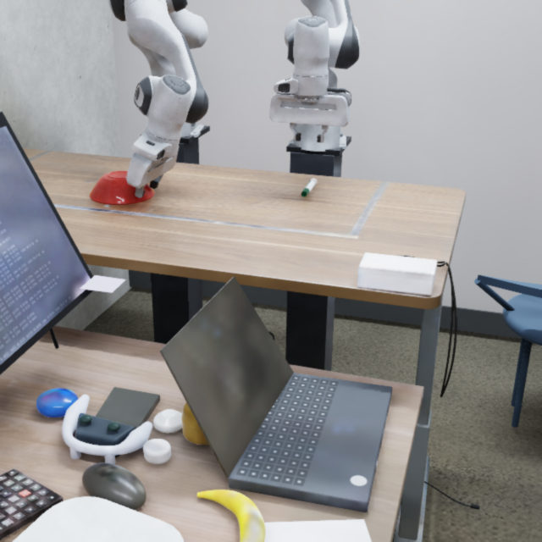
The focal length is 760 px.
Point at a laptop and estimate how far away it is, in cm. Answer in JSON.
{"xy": [270, 413], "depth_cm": 131.1}
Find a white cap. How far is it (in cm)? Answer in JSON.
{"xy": [152, 455], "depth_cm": 119.9}
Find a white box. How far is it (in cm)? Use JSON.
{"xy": [374, 265], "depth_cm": 141.6}
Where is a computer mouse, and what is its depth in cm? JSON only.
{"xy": [112, 476], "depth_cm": 112.5}
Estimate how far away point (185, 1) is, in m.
2.072
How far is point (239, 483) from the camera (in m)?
1.148
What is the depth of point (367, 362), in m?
2.961
